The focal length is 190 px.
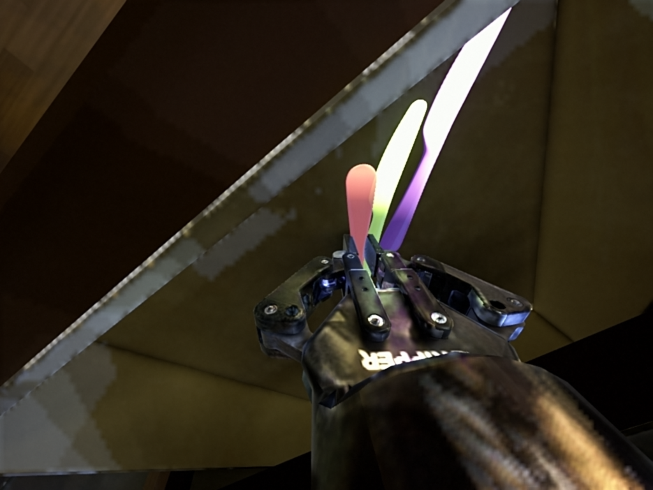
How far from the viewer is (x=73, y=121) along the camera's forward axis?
22 mm

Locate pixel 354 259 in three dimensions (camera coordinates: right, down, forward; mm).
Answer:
(19, 10, 124)

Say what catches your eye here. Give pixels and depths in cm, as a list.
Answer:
- purple plastic knife (393, 236): 17.6 cm
- pink plastic knife (358, 184): 13.7 cm

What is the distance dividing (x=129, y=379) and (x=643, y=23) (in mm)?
451

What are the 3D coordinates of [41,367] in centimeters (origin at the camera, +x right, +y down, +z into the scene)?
(-11.8, 5.1, 7.8)

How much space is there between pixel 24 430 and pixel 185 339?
0.340 ft

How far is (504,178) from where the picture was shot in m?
0.171

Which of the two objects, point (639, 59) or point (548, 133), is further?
point (548, 133)

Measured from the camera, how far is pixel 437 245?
204mm

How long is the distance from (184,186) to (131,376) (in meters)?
0.296

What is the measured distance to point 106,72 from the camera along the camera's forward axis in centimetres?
2.1

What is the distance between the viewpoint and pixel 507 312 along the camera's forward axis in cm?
8.4

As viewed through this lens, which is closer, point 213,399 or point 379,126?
point 379,126

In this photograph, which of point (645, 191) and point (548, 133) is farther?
point (548, 133)

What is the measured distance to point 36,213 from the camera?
0.088 ft

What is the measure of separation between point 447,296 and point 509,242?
0.181 meters

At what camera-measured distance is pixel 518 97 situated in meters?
0.135

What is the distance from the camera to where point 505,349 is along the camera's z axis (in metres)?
0.072
